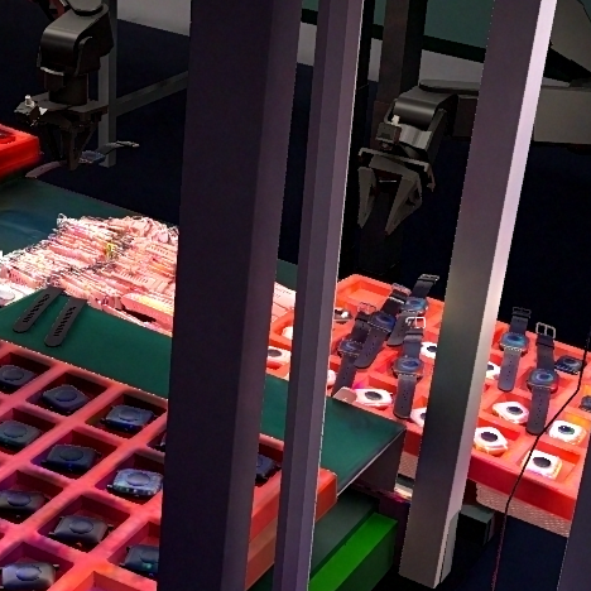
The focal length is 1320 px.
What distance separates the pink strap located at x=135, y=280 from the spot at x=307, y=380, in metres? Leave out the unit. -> 0.96
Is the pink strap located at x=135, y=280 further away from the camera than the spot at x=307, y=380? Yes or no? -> yes
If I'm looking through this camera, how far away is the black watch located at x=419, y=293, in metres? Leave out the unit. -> 1.77
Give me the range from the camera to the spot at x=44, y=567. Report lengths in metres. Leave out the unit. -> 1.07
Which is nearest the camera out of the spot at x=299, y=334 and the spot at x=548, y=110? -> spot at x=299, y=334
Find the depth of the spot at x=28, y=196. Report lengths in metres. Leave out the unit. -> 2.08
